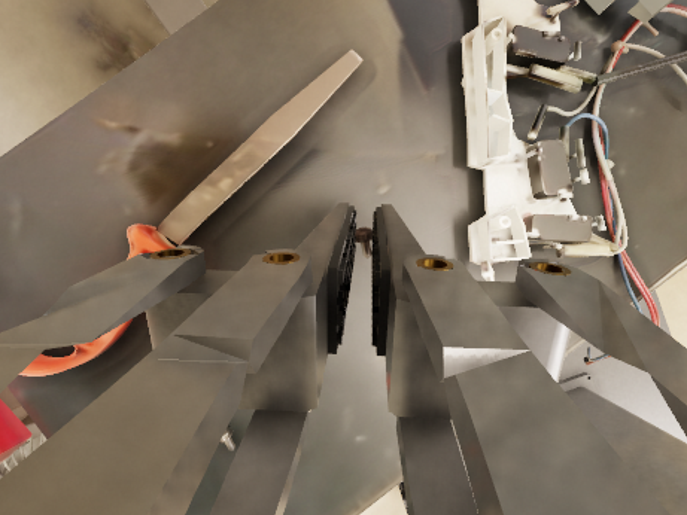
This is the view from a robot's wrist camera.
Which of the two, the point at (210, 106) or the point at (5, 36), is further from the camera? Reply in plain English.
Looking at the point at (210, 106) and the point at (5, 36), the one further back is the point at (5, 36).
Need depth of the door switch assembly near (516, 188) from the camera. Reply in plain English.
The door switch assembly near (516, 188) lies at roughly 169 millimeters from the camera.
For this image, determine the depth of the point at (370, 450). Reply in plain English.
The point at (370, 450) appears at a camera distance of 188 millimeters.
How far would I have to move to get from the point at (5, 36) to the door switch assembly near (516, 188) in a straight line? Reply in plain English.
The vector from the point at (5, 36) to the door switch assembly near (516, 188) has a length of 1492 millimeters.
